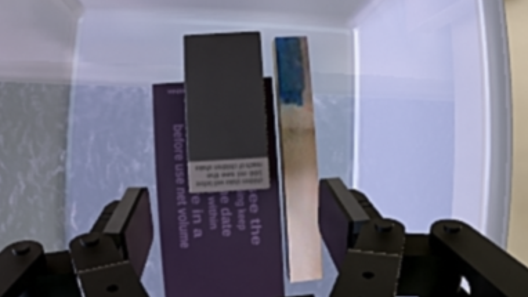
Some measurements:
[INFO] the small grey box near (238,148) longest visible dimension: 72 mm
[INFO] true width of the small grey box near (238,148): 36 mm
